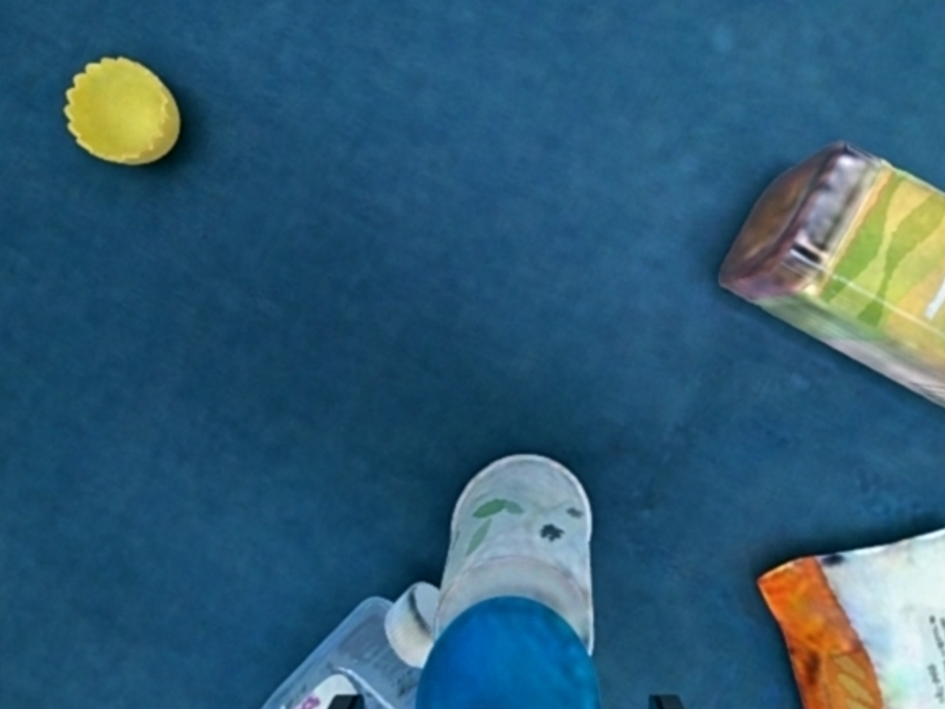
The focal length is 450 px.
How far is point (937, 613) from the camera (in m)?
0.205
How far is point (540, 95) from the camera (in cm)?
22.3
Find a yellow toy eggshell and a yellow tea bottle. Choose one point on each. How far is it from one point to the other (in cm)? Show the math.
Yellow toy eggshell: at (126, 105), depth ≈ 22.2 cm
Yellow tea bottle: at (942, 256), depth ≈ 16.3 cm
Difference in the image plane ≈ 35.7 cm
Depth difference = 22.2 − 16.3 = 5.9 cm
Distance = √(difference in the image plane² + depth difference²) = √(35.7² + 5.9²) = 36.2 cm
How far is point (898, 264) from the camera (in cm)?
16.4
